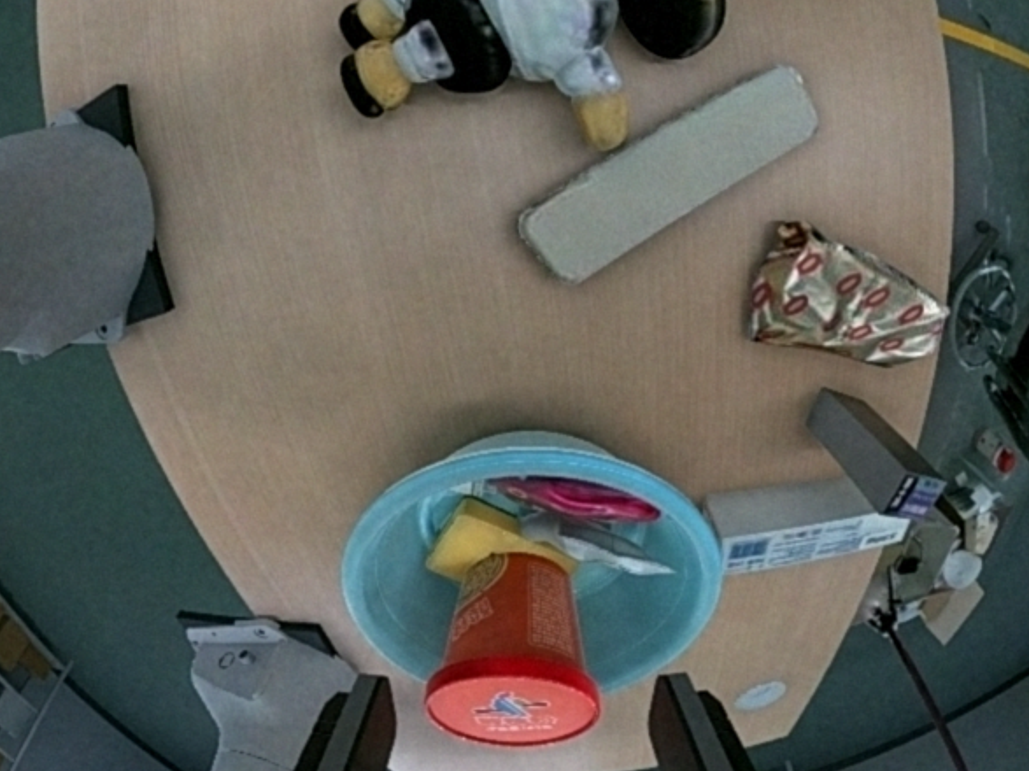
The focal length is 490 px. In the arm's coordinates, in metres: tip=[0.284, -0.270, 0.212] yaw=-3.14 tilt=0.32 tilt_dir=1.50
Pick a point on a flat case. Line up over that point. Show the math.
Flat case: at (581, 242)
Going straight down, the gripper lands at: (527, 357)
Offset right in the image ~ 0.028 m
Offset up in the image ~ 0.076 m
Image right, in the arm's axes = (cos(yaw), sin(yaw)) = (cos(-3.14), sin(-3.14)) = (-1.000, -0.002)
Image up, in the arm's axes = (-sin(yaw), cos(yaw)) = (0.002, -1.000)
Move = offset right * image right + offset up * image up = 0.028 * (-1.000, -0.002) + 0.076 * (0.002, -1.000) = (-0.028, -0.076) m
New position = tip + move = (0.284, -0.270) + (-0.028, -0.076) = (0.256, -0.346) m
Length of the move = sqrt((-0.028)**2 + (-0.076)**2) = 0.081 m
Lined up to begin with (within 0.02 m)? 0.081 >= 0.02, so no
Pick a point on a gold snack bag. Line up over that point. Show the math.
Gold snack bag: at (833, 307)
Going straight down, the gripper lands at: (527, 357)
Offset right in the image ~ 0.186 m
Offset up in the image ~ 0.052 m
Image right, in the arm's axes = (cos(yaw), sin(yaw)) = (cos(-3.14), sin(-3.14)) = (-1.000, -0.002)
Image up, in the arm's axes = (-sin(yaw), cos(yaw)) = (0.002, -1.000)
Move = offset right * image right + offset up * image up = 0.186 * (-1.000, -0.002) + 0.052 * (0.002, -1.000) = (-0.186, -0.052) m
New position = tip + move = (0.284, -0.270) + (-0.186, -0.052) = (0.098, -0.322) m
Length of the move = sqrt((-0.186)**2 + (-0.052)**2) = 0.193 m
Lined up to begin with (within 0.02 m)? 0.193 >= 0.02, so no
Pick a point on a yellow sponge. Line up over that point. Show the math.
Yellow sponge: at (454, 542)
Going straight down, the gripper lands at: (527, 357)
Offset right in the image ~ -0.050 m
Offset up in the image ~ -0.130 m
Image right, in the arm's axes = (cos(yaw), sin(yaw)) = (cos(-3.14), sin(-3.14)) = (-1.000, -0.002)
Image up, in the arm's axes = (-sin(yaw), cos(yaw)) = (0.002, -1.000)
Move = offset right * image right + offset up * image up = -0.050 * (-1.000, -0.002) + (-0.130) * (0.002, -1.000) = (0.050, 0.130) m
New position = tip + move = (0.284, -0.270) + (0.050, 0.130) = (0.334, -0.140) m
Length of the move = sqrt(0.050**2 + 0.130**2) = 0.139 m
Lined up to begin with (within 0.02 m)? 0.139 >= 0.02, so no
